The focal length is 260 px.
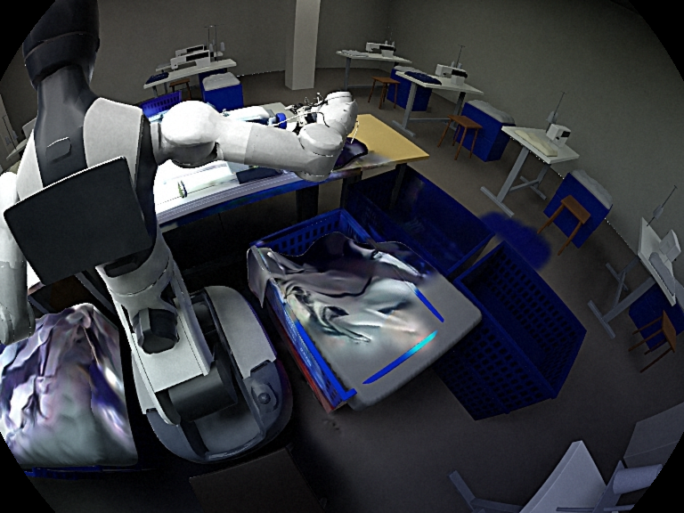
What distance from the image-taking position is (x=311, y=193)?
4.262 ft

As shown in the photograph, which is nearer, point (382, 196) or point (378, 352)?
point (378, 352)

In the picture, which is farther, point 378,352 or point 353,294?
point 353,294

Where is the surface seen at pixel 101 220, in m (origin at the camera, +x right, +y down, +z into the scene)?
(-0.390, -0.059, 0.303)

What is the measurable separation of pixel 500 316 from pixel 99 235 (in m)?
1.491

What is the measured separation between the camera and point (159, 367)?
60.4 cm

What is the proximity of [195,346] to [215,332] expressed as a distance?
1.165 ft

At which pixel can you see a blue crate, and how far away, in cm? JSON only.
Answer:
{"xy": [298, 241], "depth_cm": 104.5}

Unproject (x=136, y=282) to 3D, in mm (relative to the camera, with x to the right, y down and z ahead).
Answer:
(-523, 67, 531)

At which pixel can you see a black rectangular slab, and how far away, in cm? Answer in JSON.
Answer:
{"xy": [254, 176], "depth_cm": 89.3}

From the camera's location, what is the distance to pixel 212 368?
66.6 cm

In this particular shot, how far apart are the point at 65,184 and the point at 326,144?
0.487 meters

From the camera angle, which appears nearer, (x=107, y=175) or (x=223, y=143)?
(x=107, y=175)

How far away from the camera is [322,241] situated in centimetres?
105.8

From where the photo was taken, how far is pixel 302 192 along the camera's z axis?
1.337m

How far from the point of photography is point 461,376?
3.442ft

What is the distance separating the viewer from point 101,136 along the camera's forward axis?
27.4 centimetres

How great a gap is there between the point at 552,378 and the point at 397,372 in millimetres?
703

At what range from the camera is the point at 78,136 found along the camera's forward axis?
0.792 ft
